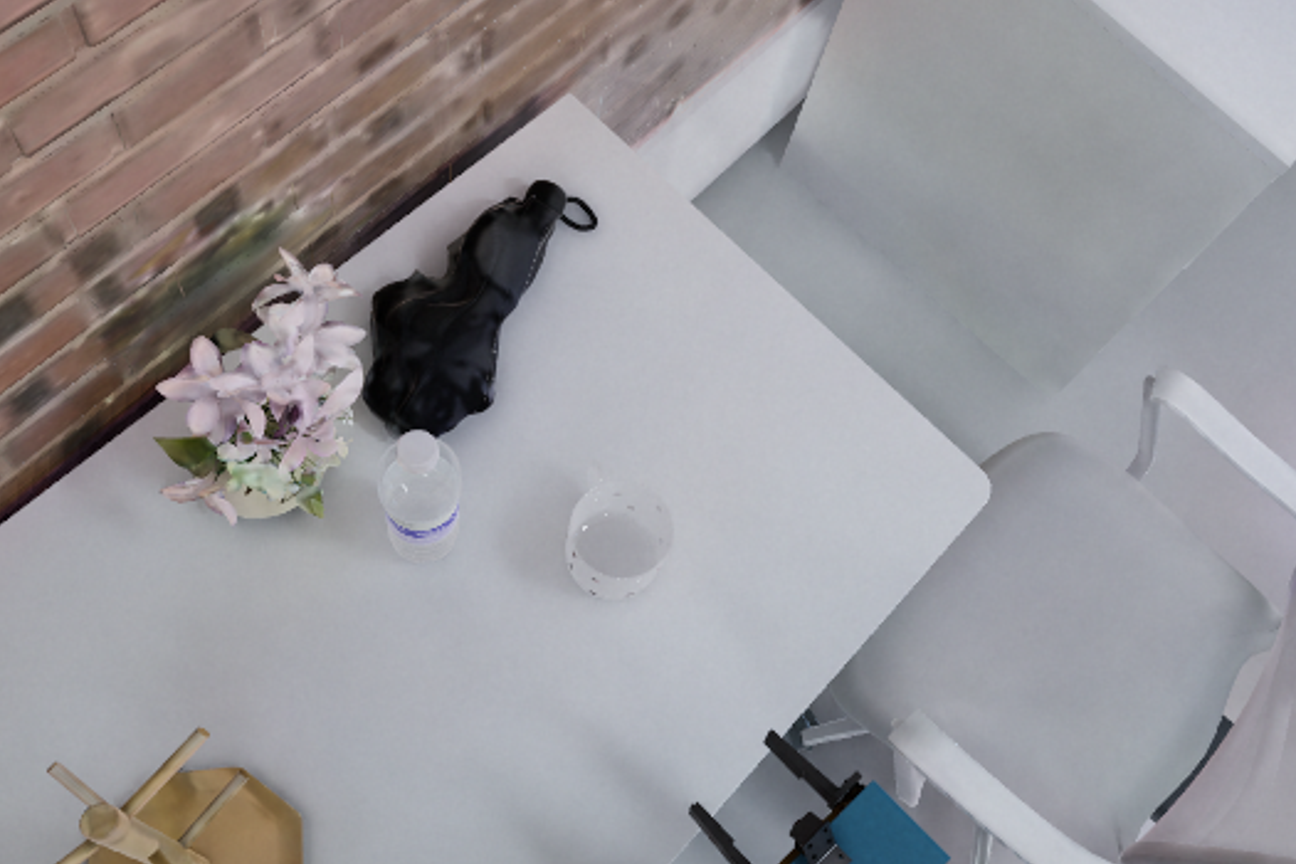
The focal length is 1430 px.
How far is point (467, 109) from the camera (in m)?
1.42
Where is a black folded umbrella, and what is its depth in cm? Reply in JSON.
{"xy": [420, 339], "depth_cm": 127.6}
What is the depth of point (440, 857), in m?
1.19
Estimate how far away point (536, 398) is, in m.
1.36
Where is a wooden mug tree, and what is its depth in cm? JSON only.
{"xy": [218, 845], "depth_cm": 114.3}
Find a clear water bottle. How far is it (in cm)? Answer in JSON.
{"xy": [408, 517], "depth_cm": 113.4}
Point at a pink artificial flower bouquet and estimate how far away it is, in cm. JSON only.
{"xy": [243, 391], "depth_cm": 112.8}
